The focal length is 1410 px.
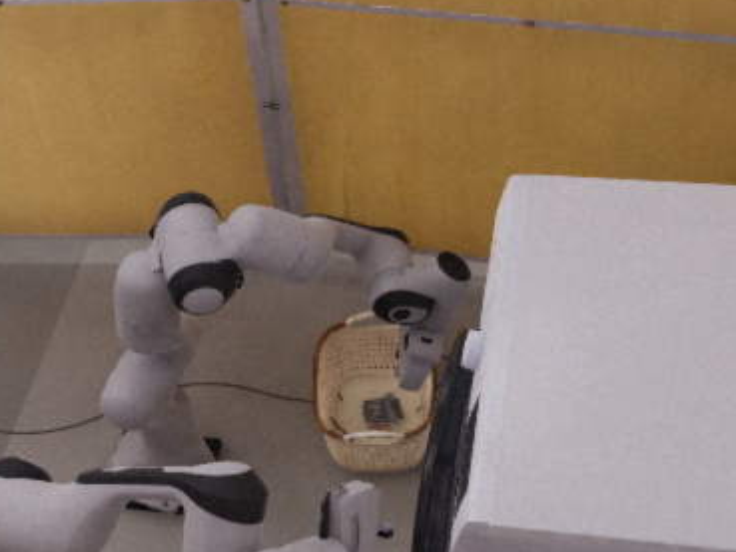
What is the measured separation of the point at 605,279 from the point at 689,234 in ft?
0.477

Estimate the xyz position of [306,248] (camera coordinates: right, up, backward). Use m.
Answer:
(-0.101, 0.046, -2.303)

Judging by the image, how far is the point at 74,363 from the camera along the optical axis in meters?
3.010

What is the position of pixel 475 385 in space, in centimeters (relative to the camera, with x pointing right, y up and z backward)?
(14.3, -14.6, -190.3)

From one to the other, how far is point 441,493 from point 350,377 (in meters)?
0.963

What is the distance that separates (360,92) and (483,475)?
1.165 meters

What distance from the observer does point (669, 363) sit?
72.30 inches

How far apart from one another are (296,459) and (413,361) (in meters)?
0.399

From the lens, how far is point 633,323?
1884 millimetres

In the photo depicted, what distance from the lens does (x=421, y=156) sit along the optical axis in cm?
282.8

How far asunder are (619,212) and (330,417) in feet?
3.274

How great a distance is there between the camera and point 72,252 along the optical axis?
127.33 inches

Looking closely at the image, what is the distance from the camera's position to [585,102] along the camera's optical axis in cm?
261.8

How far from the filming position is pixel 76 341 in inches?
120.10

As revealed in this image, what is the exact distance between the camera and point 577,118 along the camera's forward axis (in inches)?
104.47

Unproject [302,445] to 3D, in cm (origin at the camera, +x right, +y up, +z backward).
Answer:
(-13.2, -33.8, -282.8)

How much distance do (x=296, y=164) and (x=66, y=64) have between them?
1.678 feet

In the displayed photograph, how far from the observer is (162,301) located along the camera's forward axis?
2.316 m
